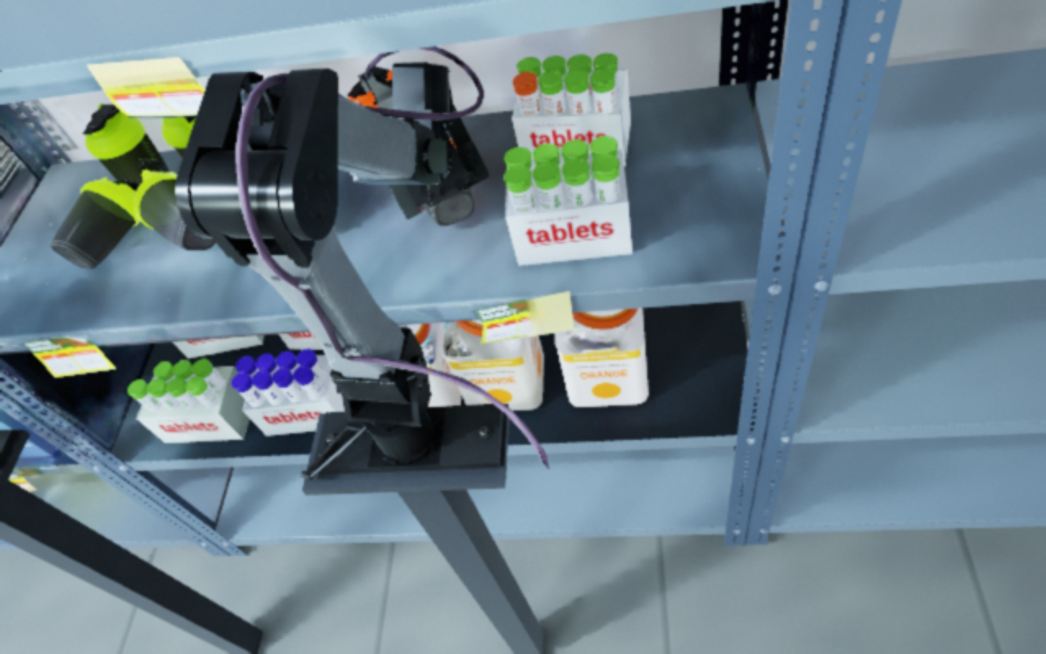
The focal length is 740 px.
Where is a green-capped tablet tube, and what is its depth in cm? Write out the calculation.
Location: (546, 183)
Edges: (545, 162), (550, 209)
Apparent size = √((550 - 545)² + (209 - 162)²) = 47 px
Physical size ≈ 5.5 cm
Depth = focal length × physical size / apparent size = 740 × 5.5 / 47 = 86.6 cm
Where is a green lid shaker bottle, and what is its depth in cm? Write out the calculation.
Location: (85, 223)
Edges: (73, 263), (112, 201)
Apparent size = √((112 - 73)² + (263 - 201)²) = 73 px
Physical size ≈ 11.1 cm
Depth = focal length × physical size / apparent size = 740 × 11.1 / 73 = 112.5 cm
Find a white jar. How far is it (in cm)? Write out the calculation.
Location: (595, 370)
Edges: (560, 361), (645, 355)
Apparent size = √((645 - 560)² + (361 - 355)²) = 85 px
Physical size ≈ 13.0 cm
Depth = focal length × physical size / apparent size = 740 × 13.0 / 85 = 113.2 cm
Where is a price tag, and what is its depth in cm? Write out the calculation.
Location: (157, 95)
Edges: (104, 93), (200, 85)
Apparent size = √((200 - 104)² + (93 - 85)²) = 96 px
Physical size ≈ 9.5 cm
Depth = focal length × physical size / apparent size = 740 × 9.5 / 96 = 73.2 cm
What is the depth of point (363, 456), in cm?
81.4
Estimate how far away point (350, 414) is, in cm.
76.0
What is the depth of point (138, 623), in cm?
168.5
